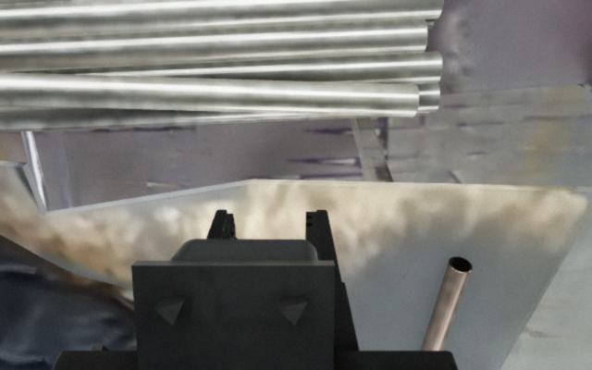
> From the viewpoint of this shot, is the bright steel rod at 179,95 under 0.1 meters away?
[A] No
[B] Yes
[A] No
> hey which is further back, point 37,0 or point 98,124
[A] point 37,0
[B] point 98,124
[B] point 98,124
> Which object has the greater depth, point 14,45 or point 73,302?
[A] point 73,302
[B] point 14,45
[A] point 73,302
